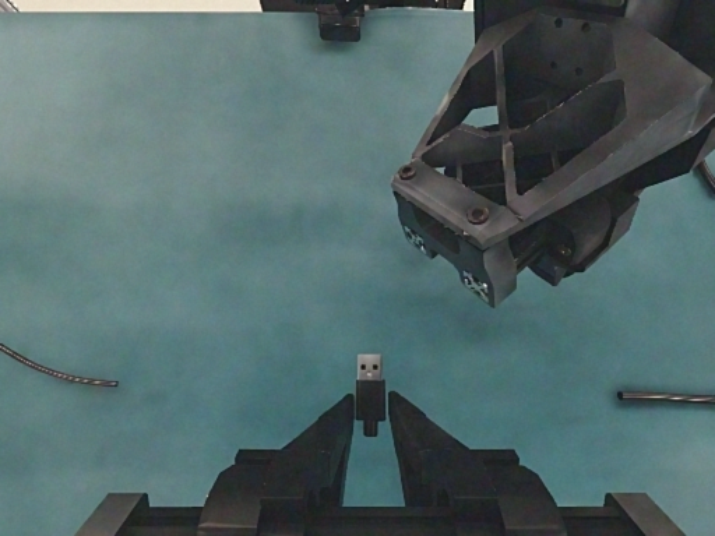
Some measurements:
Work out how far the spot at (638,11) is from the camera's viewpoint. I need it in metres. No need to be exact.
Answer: I'd estimate 0.10m.
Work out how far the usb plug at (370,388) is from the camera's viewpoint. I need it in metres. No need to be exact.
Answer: I'd estimate 0.18m.
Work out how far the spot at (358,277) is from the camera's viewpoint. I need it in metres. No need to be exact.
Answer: I'd estimate 0.26m.
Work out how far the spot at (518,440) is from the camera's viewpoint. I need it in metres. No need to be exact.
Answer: I'd estimate 0.24m.
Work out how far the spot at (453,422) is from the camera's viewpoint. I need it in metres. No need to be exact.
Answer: I'd estimate 0.24m.
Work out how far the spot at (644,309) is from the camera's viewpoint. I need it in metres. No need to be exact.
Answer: I'd estimate 0.25m.
